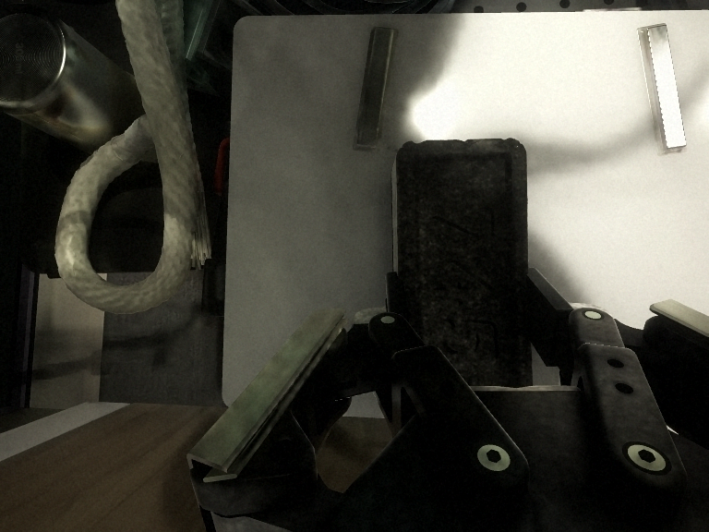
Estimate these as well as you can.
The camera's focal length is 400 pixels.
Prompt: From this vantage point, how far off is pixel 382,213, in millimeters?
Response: Roughly 200 millimeters

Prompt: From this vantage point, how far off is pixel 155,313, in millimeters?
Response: Roughly 1143 millimeters

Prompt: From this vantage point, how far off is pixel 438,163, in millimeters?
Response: Roughly 156 millimeters

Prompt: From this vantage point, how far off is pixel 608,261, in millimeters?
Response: Roughly 192 millimeters

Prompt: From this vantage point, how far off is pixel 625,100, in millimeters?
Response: Roughly 192 millimeters

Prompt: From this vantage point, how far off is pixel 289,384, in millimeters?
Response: Roughly 92 millimeters

